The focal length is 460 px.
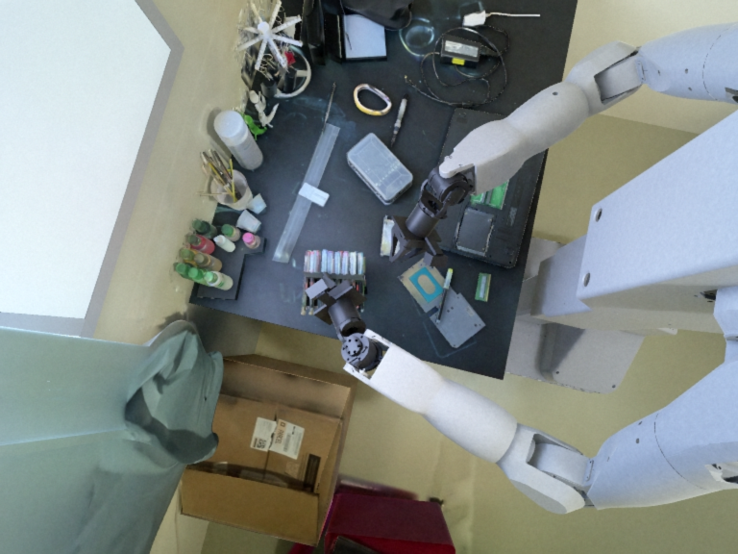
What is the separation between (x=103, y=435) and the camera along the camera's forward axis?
784mm

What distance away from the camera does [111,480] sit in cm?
92.3

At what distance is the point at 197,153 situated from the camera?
3.439ft

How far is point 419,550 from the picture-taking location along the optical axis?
4.548 feet

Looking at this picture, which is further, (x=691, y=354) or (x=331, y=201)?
(x=691, y=354)

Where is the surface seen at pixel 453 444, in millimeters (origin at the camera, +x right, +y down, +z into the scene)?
(333, 665, 1816)

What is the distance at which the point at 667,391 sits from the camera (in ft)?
5.958

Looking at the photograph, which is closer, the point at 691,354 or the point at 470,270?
the point at 470,270

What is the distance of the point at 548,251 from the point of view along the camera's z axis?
1660 mm

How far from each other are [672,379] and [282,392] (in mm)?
1525

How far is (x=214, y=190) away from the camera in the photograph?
3.708ft

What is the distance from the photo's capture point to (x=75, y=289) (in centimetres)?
75.1

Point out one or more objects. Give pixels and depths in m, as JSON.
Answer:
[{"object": "flat rectangular plate", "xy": [459, 314], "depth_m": 1.141}, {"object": "white keychain stand", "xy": [272, 71], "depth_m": 1.143}, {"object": "black power cable", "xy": [464, 105], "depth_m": 1.210}, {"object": "flat pale blue rectangle", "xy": [370, 47], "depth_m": 1.235}, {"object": "lidded parts box", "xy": [376, 172], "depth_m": 1.153}]

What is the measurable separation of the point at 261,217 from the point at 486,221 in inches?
22.77

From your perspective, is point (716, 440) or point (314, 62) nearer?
point (716, 440)

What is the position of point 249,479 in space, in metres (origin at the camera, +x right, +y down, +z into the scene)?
(-0.373, 0.631, 1.428)

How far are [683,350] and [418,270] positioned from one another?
4.456ft

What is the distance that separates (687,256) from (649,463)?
0.297 meters
